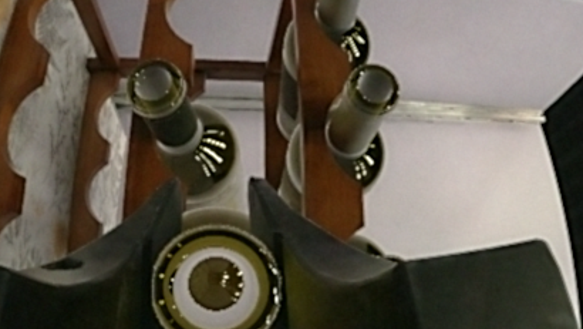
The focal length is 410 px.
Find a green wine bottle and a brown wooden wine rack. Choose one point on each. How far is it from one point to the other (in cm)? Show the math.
Green wine bottle: at (211, 305), depth ≈ 34.3 cm
Brown wooden wine rack: at (297, 3), depth ≈ 29.6 cm
Difference across the image ≈ 26.1 cm
Depth difference = 34.3 - 29.6 = 4.7 cm
Straight-line distance = √(difference across the image² + depth difference²) = √(26.1² + 4.7²) = 26.5 cm
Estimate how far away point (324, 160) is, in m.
0.252
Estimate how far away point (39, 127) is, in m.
0.361
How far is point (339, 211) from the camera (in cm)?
24.0
